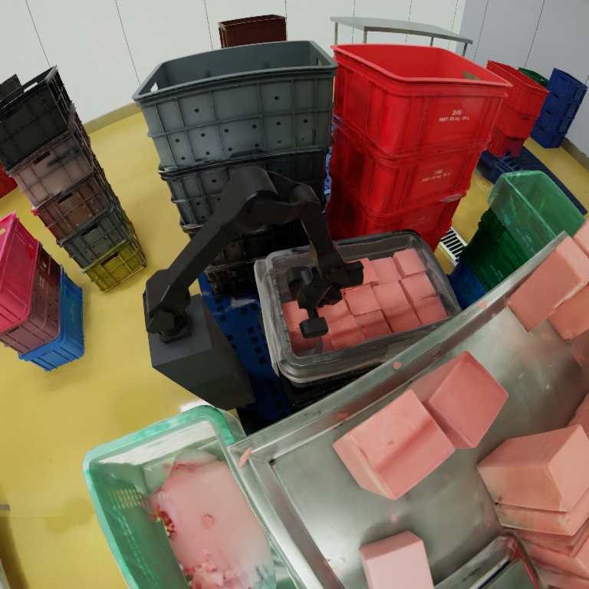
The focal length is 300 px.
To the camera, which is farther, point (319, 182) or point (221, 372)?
point (319, 182)

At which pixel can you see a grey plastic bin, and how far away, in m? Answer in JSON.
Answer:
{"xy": [346, 241], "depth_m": 0.902}

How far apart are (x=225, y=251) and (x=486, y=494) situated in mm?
1076

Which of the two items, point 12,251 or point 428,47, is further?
point 12,251

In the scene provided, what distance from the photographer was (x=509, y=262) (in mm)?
1059

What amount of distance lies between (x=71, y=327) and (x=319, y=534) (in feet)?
5.205

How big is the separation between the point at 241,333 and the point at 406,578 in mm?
1110

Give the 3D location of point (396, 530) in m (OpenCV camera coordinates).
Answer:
(0.168, 0.390, 0.371)

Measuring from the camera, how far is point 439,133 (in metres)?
0.723

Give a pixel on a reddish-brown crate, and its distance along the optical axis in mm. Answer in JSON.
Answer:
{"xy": [66, 215], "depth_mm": 1092}

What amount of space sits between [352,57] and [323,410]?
0.847 metres

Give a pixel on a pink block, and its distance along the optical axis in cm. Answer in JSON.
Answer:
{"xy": [531, 478], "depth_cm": 26.8}

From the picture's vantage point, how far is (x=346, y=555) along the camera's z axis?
0.354 metres

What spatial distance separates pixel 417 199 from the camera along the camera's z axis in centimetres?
95.8

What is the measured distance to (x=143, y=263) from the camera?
1.633 meters

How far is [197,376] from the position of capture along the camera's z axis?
69.7 centimetres

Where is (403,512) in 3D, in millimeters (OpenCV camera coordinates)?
(182, 363, 386)

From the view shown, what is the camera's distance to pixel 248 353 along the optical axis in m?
1.241

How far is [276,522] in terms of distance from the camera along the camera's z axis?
1.231 feet

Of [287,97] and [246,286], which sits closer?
[287,97]

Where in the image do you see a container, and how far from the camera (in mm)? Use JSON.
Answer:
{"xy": [357, 360], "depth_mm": 736}
